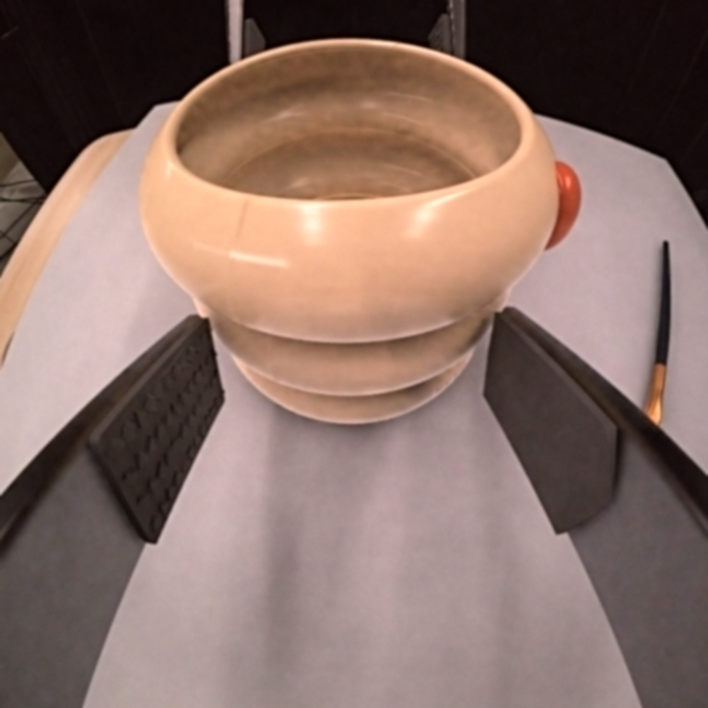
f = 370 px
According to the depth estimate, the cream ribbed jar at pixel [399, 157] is 0.131 meters from the camera.
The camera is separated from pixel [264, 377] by 0.115 meters.
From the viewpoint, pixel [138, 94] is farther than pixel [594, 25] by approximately 0.250 meters.
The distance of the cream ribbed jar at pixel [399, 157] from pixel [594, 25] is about 1.202 meters.
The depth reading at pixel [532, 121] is 0.062 meters.
